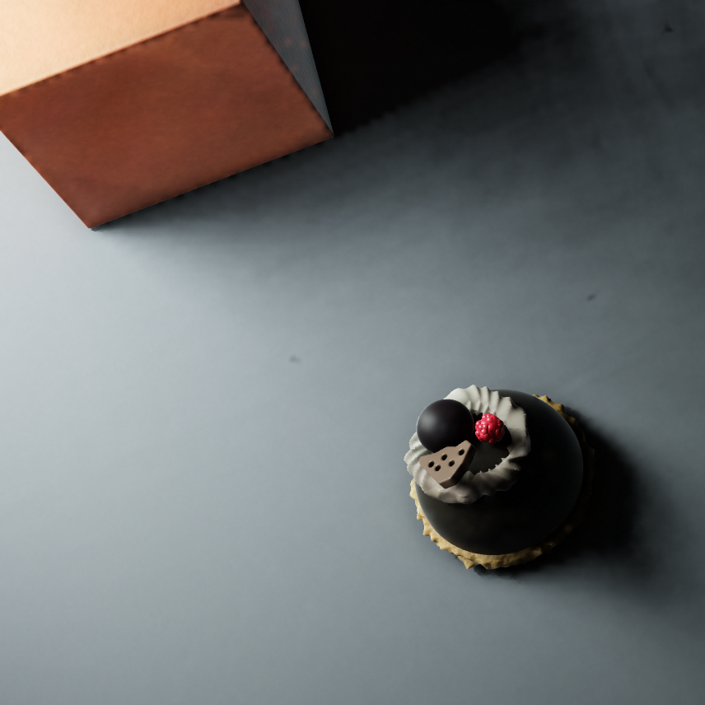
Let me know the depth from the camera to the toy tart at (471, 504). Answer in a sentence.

The image puts the toy tart at (471, 504) at a depth of 95.1 centimetres.

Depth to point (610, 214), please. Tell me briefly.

The z-distance from the camera to point (610, 214) is 101.3 centimetres.

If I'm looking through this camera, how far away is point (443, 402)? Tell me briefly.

The image puts point (443, 402) at a depth of 95.5 centimetres.

